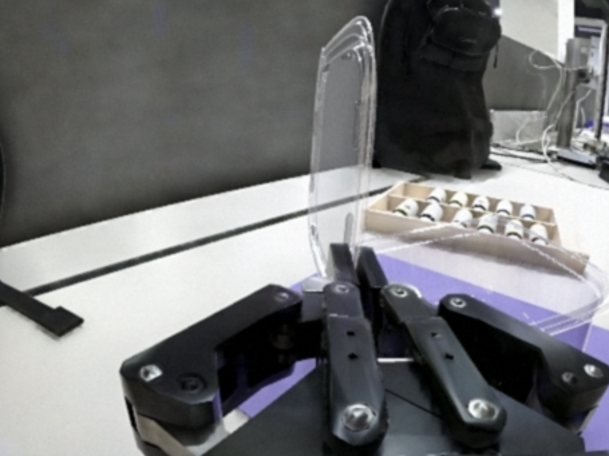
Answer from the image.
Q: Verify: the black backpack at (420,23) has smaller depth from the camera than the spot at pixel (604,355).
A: nope
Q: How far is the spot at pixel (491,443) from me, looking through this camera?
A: 7.1cm
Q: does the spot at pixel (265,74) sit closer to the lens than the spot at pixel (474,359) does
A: nope
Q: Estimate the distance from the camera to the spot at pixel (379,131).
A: 83.6cm
